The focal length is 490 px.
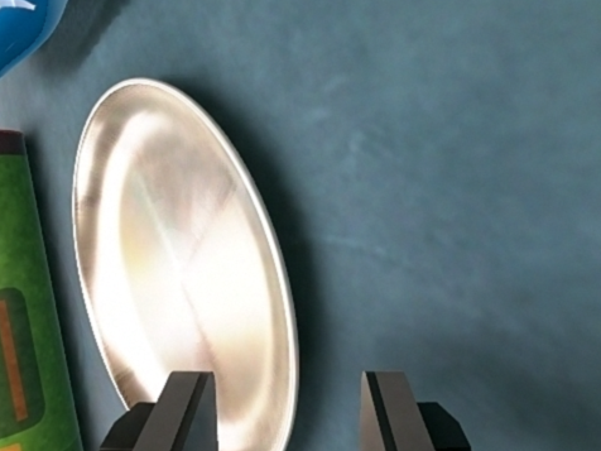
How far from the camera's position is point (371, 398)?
77 millimetres

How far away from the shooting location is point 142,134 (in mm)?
176

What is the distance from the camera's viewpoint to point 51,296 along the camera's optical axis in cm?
28.7

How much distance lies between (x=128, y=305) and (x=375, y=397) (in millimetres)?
163

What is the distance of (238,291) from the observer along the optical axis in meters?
0.151

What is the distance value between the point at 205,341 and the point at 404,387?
10.6cm

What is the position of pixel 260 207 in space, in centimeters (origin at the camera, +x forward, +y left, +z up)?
(11.9, 1.0, 0.4)

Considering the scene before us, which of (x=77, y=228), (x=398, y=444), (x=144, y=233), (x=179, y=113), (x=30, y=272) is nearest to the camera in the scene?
(x=398, y=444)

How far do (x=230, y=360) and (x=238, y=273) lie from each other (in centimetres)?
3.2

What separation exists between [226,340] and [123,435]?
87 mm

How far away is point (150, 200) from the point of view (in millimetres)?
183

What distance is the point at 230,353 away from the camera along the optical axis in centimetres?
16.1

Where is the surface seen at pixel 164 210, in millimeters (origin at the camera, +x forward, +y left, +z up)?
(176, 49, 6)

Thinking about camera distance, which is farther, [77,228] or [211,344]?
[77,228]

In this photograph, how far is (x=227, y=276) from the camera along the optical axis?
0.154m

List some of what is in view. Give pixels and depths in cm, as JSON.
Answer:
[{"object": "silver round plate", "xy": [187, 216], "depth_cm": 16.5}, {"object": "green chips can", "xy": [3, 394], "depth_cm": 25.7}]

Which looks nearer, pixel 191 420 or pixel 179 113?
pixel 191 420

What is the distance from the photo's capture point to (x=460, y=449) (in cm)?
7.2
